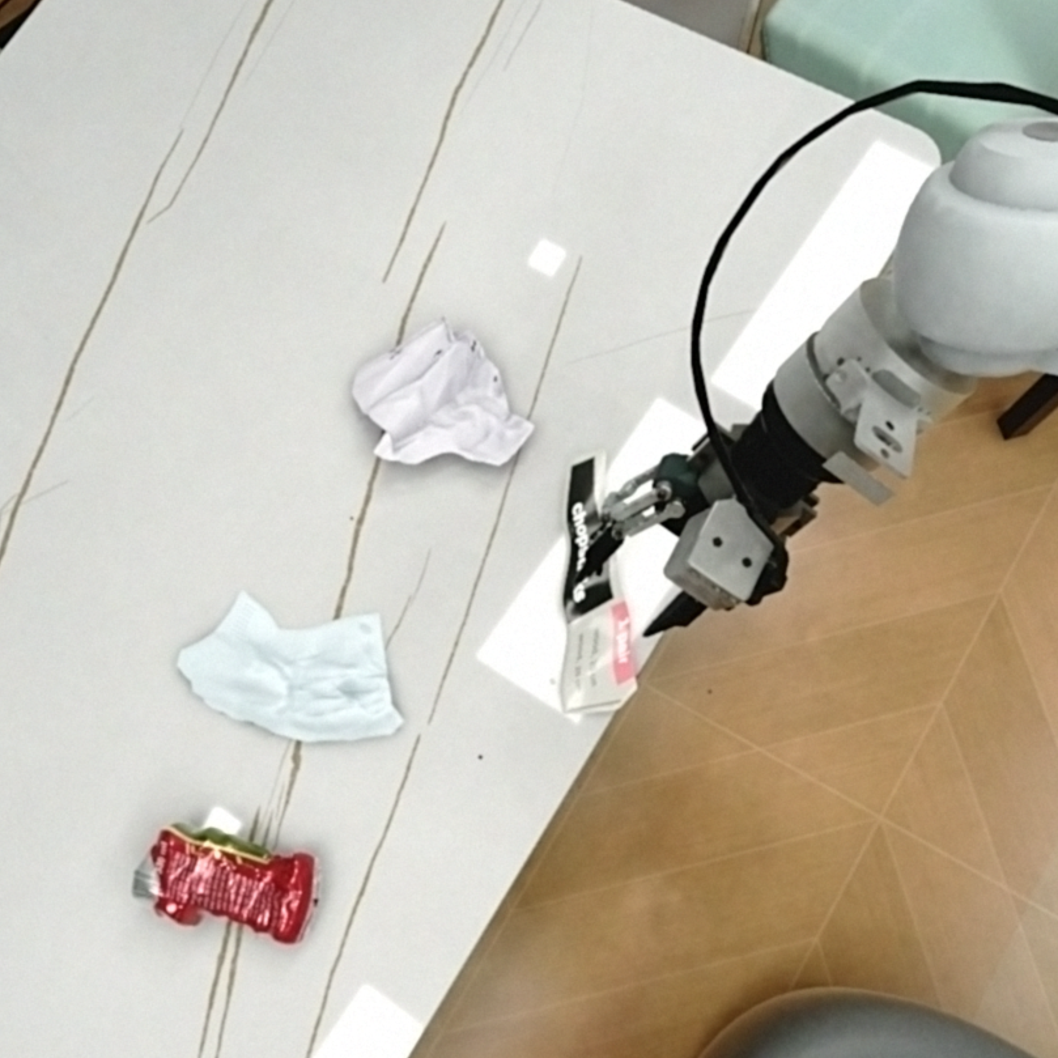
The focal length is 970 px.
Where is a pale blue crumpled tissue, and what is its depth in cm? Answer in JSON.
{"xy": [331, 671], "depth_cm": 71.7}
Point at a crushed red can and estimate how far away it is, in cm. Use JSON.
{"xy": [225, 871], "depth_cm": 66.6}
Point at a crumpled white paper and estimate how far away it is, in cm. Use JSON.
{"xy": [438, 400], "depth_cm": 74.8}
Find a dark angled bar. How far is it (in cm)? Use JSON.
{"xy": [1037, 404], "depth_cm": 140.6}
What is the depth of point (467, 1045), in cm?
139.0
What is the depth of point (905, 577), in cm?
148.2
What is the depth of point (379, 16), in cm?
85.4
